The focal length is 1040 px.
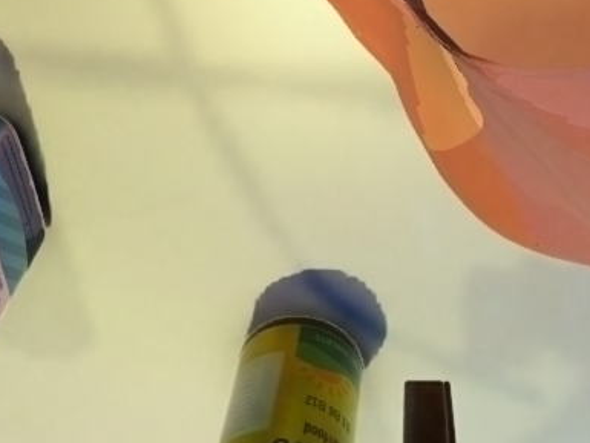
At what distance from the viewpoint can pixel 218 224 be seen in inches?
15.05

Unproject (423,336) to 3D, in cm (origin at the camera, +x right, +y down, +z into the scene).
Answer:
(5.0, 4.5, 40.0)

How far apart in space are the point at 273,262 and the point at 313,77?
3.10 inches

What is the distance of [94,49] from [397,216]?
0.118m

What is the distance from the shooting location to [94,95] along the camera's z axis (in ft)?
1.176

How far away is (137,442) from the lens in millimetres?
454

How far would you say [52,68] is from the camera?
1.163 ft

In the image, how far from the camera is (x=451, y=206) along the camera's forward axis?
36.5 centimetres

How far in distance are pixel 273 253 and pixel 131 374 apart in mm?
91

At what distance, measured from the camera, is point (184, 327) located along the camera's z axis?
41.3 cm

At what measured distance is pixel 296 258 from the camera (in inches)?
15.21

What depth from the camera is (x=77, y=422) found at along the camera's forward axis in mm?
452

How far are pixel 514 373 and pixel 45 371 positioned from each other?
19.4cm

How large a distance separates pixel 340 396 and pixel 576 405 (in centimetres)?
10.5

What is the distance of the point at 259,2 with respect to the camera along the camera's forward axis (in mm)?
331

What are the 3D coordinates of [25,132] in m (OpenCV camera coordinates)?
(-0.094, -0.031, 0.370)

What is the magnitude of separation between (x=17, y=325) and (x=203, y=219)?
0.098 meters

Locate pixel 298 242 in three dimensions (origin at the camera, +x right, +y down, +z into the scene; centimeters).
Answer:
(0.1, 0.8, 38.2)
